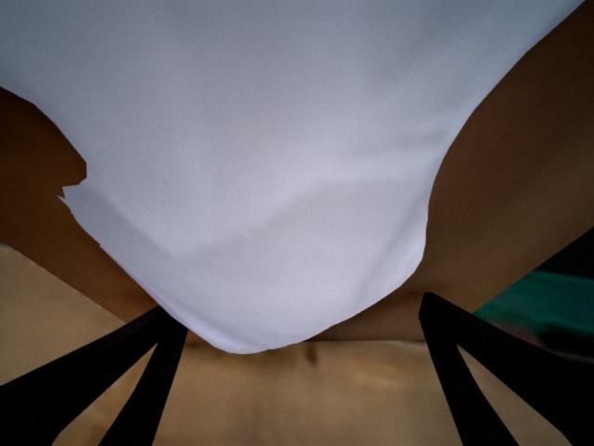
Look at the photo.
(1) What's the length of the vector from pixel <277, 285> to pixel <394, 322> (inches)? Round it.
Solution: 4 in
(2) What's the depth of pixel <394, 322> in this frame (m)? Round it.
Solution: 0.14 m
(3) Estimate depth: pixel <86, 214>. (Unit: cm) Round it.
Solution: 7 cm
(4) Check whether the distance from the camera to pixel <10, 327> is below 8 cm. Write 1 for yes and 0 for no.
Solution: 0
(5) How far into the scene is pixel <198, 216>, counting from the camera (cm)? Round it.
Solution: 6 cm
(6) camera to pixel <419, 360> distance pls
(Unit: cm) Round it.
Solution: 16 cm
